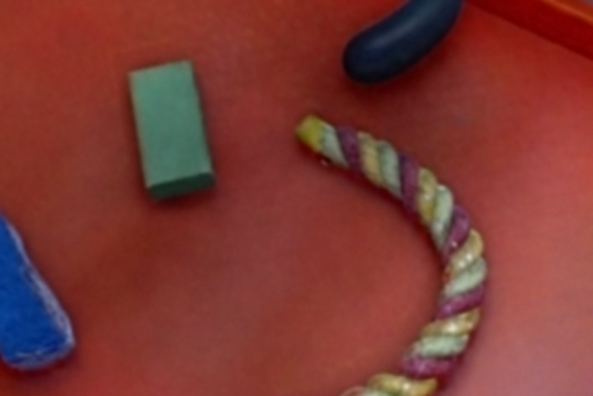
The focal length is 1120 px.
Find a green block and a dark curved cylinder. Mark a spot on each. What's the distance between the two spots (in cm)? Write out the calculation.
Green block: pixel (180, 130), depth ≈ 48.8 cm
Dark curved cylinder: pixel (407, 31), depth ≈ 49.5 cm
Offset across the image ≈ 10.8 cm
Depth offset = 49.5 - 48.8 = 0.7 cm
Straight-line distance = sqrt(offset across the image^2 + depth offset^2) = sqrt(10.8^2 + 0.7^2) = 10.8 cm
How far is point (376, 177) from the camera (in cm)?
47.7
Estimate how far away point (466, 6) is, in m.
0.533
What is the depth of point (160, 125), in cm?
48.9
